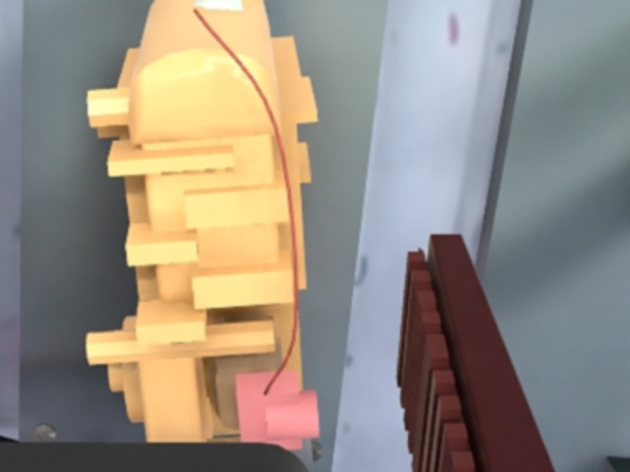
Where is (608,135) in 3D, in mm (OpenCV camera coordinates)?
(58, -20, 234)

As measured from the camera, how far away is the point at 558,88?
229 millimetres

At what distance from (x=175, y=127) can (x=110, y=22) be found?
0.253 ft

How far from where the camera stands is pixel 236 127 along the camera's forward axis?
150 millimetres

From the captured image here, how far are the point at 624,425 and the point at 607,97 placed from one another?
0.075 metres

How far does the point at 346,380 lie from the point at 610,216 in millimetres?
67

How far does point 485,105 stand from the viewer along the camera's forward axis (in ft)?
0.784

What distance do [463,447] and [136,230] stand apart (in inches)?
2.32

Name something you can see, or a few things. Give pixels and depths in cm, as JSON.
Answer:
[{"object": "tan subassembly", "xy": [189, 385], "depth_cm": 17.1}]

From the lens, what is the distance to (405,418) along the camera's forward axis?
0.146 m

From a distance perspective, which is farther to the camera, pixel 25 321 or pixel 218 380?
pixel 25 321

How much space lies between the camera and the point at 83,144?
0.746ft

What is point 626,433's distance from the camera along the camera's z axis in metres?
0.261

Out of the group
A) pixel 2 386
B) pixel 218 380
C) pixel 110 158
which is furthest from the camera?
pixel 2 386

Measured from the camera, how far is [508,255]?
0.797 feet

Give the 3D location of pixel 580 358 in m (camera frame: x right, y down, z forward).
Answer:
(0.056, 0.026, 0.253)

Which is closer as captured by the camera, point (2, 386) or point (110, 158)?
point (110, 158)

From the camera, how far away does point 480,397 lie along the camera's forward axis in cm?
12.0
